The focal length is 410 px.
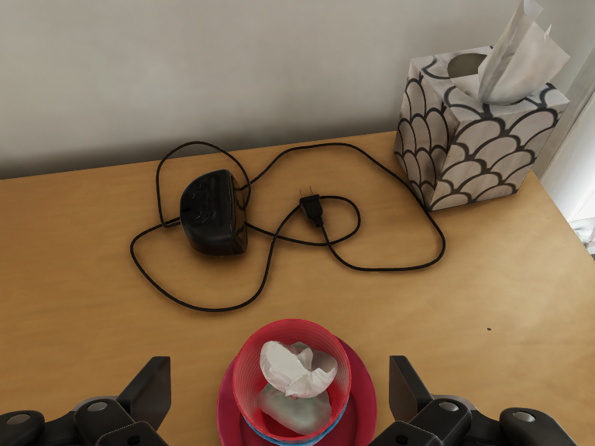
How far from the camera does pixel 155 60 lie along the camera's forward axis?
48.1cm

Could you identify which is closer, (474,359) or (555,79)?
(474,359)

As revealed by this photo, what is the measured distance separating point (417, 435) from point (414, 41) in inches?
19.85

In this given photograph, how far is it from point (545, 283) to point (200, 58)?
454mm

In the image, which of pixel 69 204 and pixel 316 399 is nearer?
pixel 316 399

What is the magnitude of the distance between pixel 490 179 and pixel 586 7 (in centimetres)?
25.9

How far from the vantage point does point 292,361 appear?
0.839ft

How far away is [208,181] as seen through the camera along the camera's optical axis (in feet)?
1.480

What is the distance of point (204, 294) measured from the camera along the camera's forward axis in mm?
416

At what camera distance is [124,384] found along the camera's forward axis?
14.35 inches

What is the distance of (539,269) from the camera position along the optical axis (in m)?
0.421

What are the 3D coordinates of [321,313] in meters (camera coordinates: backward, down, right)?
(-0.399, 0.089, 0.024)

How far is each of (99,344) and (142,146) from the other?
294 mm

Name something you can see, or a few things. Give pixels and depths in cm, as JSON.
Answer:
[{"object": "black cable", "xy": [312, 207], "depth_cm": 45.8}, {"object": "patterned tissue box", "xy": [451, 125], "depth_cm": 38.0}]

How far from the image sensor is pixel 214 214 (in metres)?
0.423

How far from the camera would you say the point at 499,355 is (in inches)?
14.53

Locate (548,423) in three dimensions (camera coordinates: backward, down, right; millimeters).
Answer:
(-107, 53, 66)

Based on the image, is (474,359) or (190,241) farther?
(190,241)
